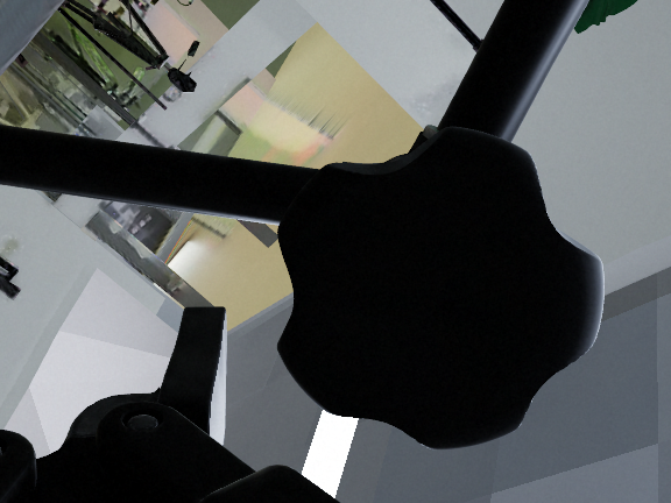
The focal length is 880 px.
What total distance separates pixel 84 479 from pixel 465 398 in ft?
0.340

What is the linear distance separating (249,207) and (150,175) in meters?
0.033

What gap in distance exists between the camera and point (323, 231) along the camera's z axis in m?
0.187

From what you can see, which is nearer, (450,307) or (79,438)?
(79,438)

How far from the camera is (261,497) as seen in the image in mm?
90

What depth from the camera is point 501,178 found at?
0.182 meters

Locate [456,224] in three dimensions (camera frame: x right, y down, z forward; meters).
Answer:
(0.025, -0.006, 0.184)

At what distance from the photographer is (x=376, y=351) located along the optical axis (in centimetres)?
19.2

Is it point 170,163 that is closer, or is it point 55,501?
point 55,501

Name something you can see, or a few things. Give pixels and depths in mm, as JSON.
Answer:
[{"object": "knob", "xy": [445, 269], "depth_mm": 186}]

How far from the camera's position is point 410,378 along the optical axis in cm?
19.3

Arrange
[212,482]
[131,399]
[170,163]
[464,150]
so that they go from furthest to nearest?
[170,163]
[464,150]
[131,399]
[212,482]

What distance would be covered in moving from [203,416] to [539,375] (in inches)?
3.75

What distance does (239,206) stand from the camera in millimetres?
279

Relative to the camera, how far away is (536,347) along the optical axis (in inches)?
7.46

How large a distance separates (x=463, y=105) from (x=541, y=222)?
6.5 cm

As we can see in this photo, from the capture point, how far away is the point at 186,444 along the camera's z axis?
10.6 cm

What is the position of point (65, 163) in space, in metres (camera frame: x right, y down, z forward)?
(-0.086, -0.028, 0.278)
